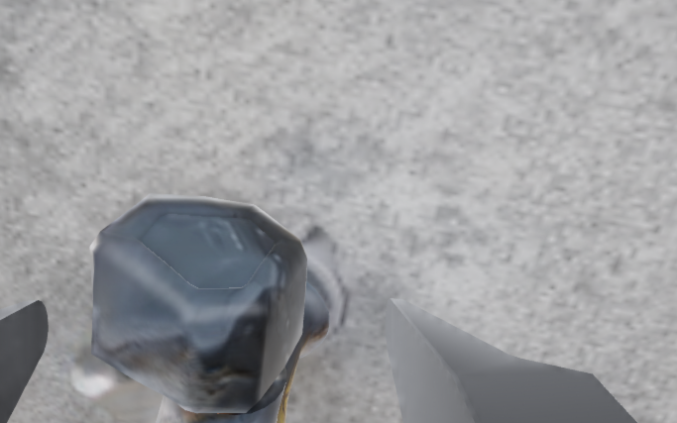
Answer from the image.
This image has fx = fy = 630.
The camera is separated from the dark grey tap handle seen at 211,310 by 73 millimeters.
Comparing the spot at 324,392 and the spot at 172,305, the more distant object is the spot at 324,392.
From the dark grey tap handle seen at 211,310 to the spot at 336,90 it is 68 millimeters.
